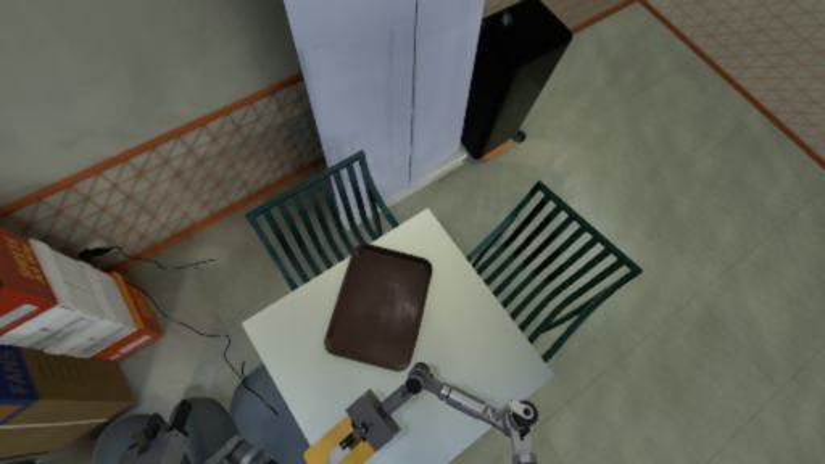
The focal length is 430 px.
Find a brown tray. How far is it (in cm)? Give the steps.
Position in the image: (392, 311)
Edges: (364, 363), (394, 249)
Size in the image = √((394 − 364)² + (363 − 249)²) = 118 px
True size ≈ 41.8 cm
Depth = focal length × true size / size in the image = 430 × 41.8 / 118 = 152.3 cm
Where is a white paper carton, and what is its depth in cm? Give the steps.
Position in the image: (70, 306)
Edges: (44, 349), (71, 259)
Size in the image = √((71 − 44)² + (349 − 259)²) = 94 px
True size ≈ 34.4 cm
Depth = focal length × true size / size in the image = 430 × 34.4 / 94 = 157.4 cm
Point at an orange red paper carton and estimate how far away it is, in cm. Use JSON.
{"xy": [131, 294], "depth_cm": 204.8}
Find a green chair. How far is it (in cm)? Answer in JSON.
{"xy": [571, 216], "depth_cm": 169.1}
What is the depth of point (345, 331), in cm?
148.7
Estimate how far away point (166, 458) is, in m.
0.853
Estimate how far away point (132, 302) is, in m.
2.002
